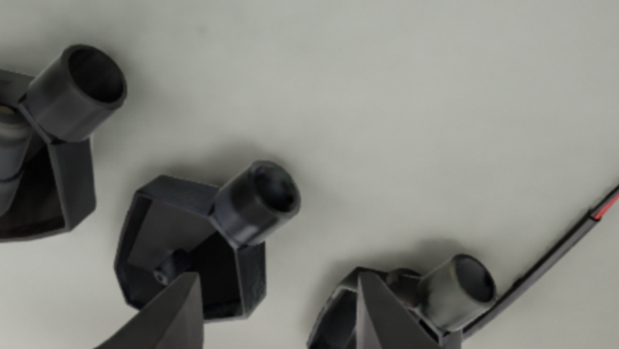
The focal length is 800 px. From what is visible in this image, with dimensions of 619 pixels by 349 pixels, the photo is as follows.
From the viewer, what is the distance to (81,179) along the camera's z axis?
0.641 ft

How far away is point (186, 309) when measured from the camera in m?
0.126

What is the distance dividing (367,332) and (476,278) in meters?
0.119

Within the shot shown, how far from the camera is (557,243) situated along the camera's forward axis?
0.222 meters

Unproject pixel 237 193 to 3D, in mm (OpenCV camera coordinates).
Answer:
(-18, 5, 201)

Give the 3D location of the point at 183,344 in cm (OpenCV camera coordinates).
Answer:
(-2.0, 2.6, 12.4)

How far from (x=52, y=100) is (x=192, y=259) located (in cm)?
9.1

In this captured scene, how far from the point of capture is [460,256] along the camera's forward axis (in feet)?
0.747

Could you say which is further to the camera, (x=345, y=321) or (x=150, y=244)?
(x=345, y=321)

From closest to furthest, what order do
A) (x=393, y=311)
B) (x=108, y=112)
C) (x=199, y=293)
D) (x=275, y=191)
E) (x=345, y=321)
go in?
(x=393, y=311) → (x=199, y=293) → (x=108, y=112) → (x=275, y=191) → (x=345, y=321)

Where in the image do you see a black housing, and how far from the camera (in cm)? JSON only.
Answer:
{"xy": [203, 235], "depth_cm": 24.8}

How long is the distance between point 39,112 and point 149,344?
0.091 m

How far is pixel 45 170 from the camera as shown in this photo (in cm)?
22.3

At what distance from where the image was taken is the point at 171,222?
0.804 feet

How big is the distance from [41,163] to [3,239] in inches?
0.97

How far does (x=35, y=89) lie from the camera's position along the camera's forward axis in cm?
18.0

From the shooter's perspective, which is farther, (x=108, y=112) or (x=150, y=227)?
(x=150, y=227)

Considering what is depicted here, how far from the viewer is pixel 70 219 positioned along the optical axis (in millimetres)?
198
